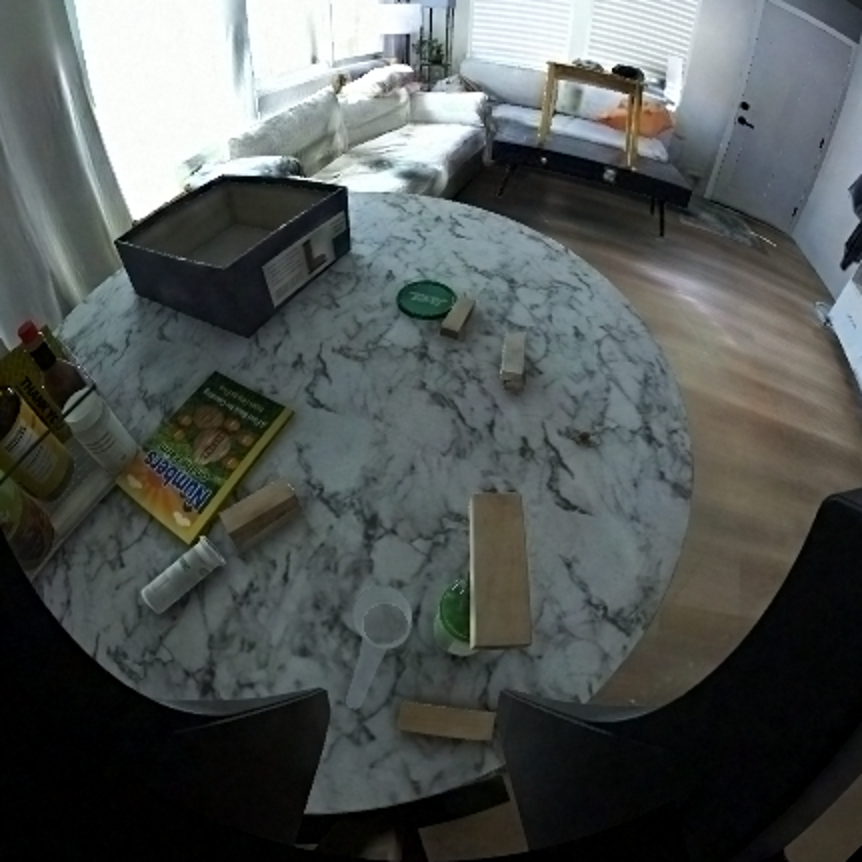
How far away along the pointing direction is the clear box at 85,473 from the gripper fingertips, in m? 0.253 meters
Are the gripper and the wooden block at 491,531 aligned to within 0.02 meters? No
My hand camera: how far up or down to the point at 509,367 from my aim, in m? Up by 0.056 meters
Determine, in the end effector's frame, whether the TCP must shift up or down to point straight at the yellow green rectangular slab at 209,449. Down
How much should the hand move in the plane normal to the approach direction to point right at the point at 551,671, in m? Right by 0.113 meters, down by 0.178 meters
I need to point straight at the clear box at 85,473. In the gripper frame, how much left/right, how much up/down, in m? Left by 0.357 meters, down by 0.035 meters
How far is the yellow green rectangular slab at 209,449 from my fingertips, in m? 0.408 meters
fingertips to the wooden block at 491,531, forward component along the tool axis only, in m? 0.094 meters
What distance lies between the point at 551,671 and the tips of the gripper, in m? 0.275 meters
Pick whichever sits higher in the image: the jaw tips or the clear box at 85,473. The clear box at 85,473
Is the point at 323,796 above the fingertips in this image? No
